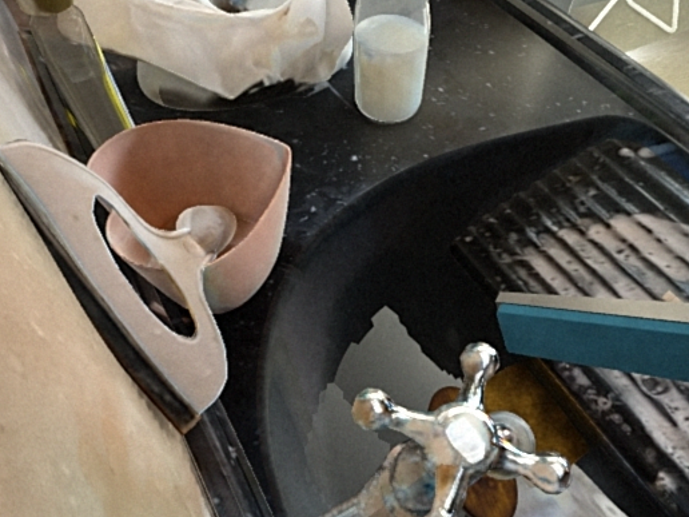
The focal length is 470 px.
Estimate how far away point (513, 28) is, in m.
0.534
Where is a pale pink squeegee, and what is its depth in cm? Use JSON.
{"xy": [151, 354], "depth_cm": 21.7}
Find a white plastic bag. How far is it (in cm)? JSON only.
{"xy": [194, 35], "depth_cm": 35.7}
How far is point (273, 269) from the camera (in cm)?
34.7
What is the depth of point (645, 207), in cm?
44.3
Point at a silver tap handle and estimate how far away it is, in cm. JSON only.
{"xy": [462, 446], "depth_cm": 9.7}
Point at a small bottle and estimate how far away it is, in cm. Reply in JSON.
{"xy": [79, 90], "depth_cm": 30.0}
